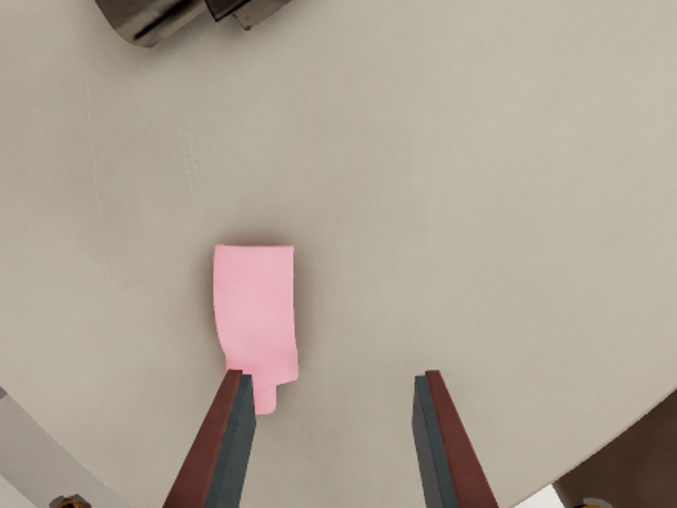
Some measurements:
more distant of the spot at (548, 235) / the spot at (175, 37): spot at (548, 235)
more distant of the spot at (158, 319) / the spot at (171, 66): spot at (158, 319)
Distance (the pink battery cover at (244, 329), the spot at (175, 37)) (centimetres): 11
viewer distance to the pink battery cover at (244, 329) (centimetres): 20
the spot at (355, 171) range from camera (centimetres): 20
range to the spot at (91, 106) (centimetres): 19
